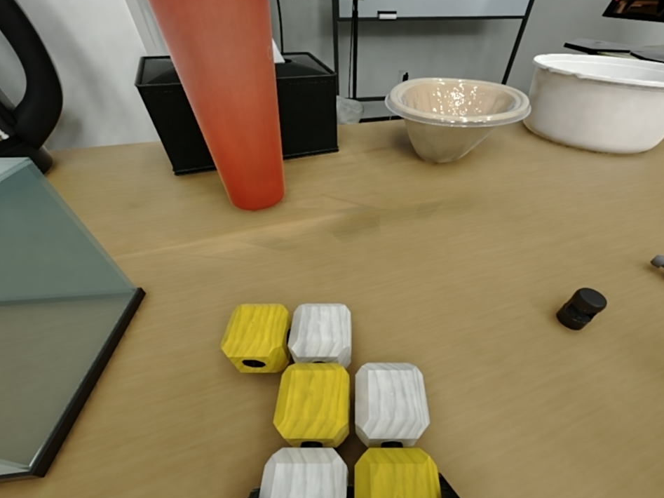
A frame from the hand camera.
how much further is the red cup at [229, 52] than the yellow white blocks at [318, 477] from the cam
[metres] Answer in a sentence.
The red cup at [229, 52] is 0.109 m farther back.
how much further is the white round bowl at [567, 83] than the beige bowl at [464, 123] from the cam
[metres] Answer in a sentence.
The white round bowl at [567, 83] is 0.080 m farther back.
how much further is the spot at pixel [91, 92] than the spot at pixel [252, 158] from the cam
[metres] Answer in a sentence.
The spot at pixel [91, 92] is 0.142 m farther back.
